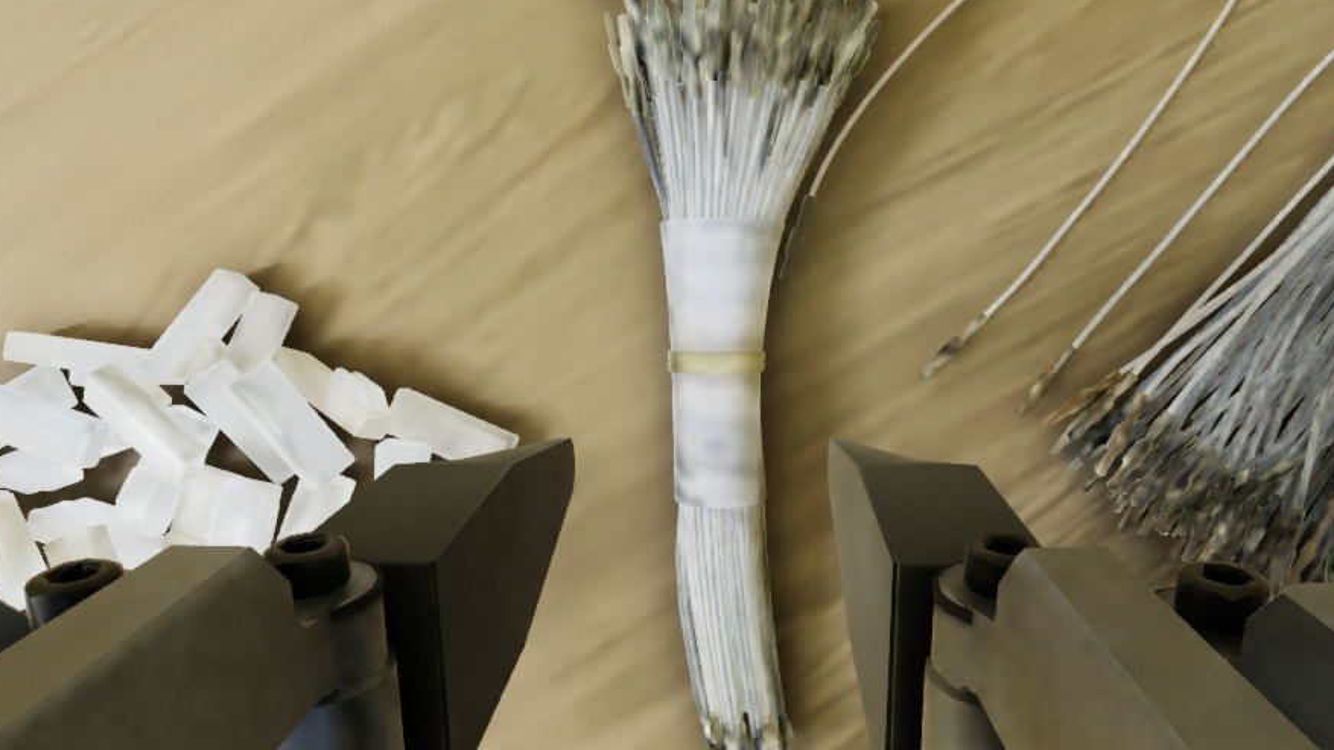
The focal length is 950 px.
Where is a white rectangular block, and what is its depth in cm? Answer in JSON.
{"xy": [276, 393], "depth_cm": 18.0}
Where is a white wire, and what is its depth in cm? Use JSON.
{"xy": [1123, 472], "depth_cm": 18.3}
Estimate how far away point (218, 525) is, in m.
0.189
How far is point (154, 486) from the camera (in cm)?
18.9
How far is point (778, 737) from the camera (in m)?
0.186
